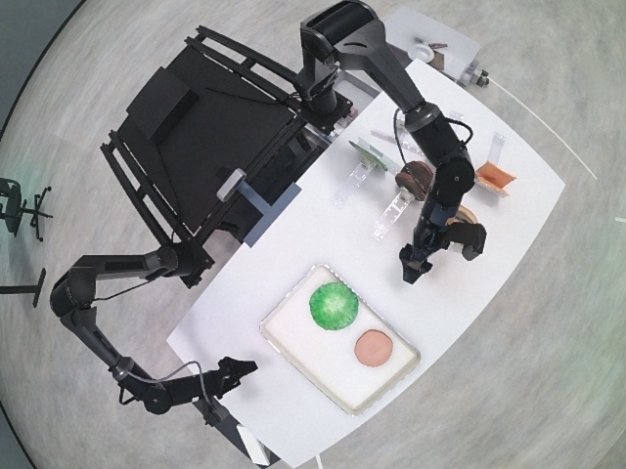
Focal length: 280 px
Edge to edge, the green lettuce @ x=340, y=305 spans 4.6 in.
Comparing how far the green lettuce @ x=340, y=305 and the black box @ x=158, y=115 are from the camera, the nearer is the green lettuce.
The distance from the clear shelf pusher rack @ x=392, y=209 to the pinkish-brown disc @ x=370, y=343 is 13.1 in.
